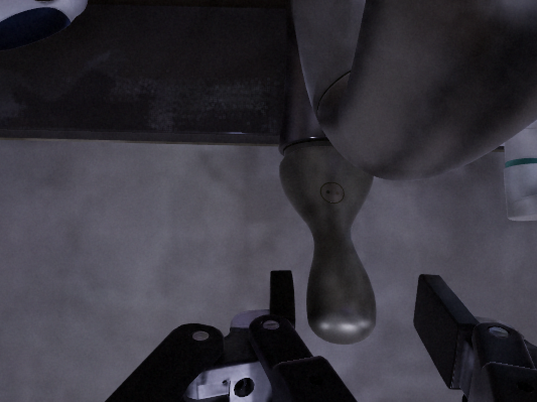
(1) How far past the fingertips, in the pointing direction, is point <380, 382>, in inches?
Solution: 4.6 in
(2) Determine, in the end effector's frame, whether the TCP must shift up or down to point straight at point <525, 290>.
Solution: down
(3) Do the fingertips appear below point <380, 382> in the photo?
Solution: no
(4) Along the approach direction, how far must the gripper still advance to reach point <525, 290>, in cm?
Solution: 14.5 cm
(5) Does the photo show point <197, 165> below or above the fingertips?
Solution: above
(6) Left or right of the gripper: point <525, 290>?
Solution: right
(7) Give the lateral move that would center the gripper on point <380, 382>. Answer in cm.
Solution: right 4.6 cm
